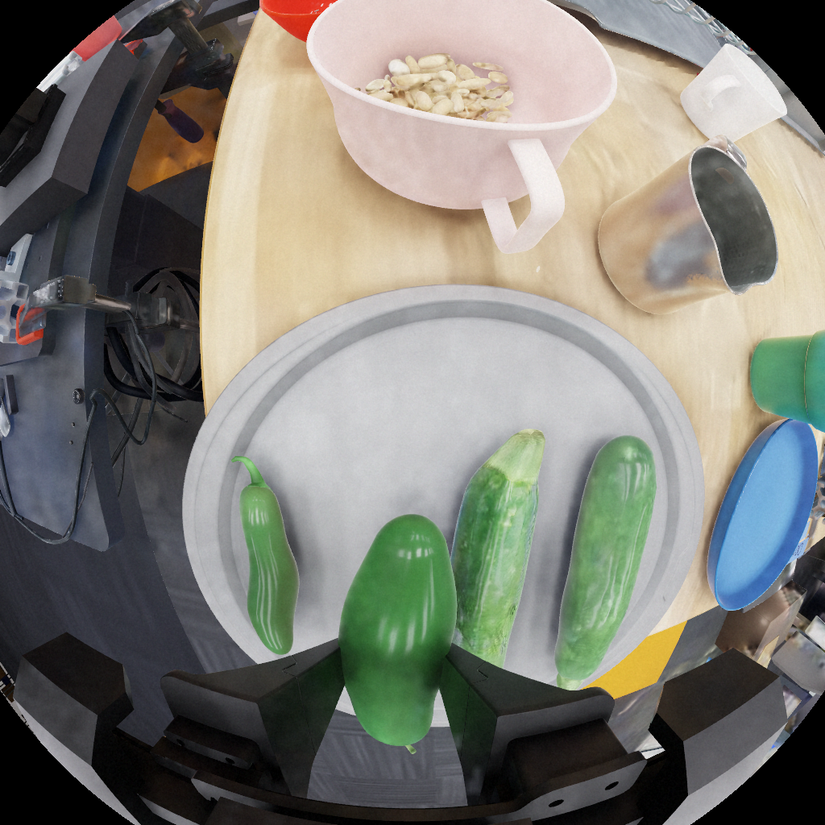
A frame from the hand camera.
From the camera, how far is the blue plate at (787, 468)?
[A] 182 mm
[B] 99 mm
[A]
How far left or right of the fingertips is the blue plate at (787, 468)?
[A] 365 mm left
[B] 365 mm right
[B]
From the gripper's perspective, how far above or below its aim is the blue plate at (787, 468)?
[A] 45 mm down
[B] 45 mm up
[B]
